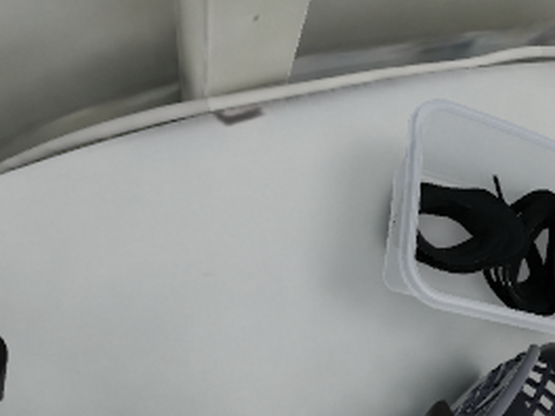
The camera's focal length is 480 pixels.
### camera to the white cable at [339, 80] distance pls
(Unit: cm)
26.7 cm

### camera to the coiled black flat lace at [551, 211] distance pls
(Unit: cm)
25.2 cm

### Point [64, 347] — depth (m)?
0.206 m

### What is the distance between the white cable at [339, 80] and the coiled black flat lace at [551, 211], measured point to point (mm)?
144 mm

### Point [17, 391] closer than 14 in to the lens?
yep

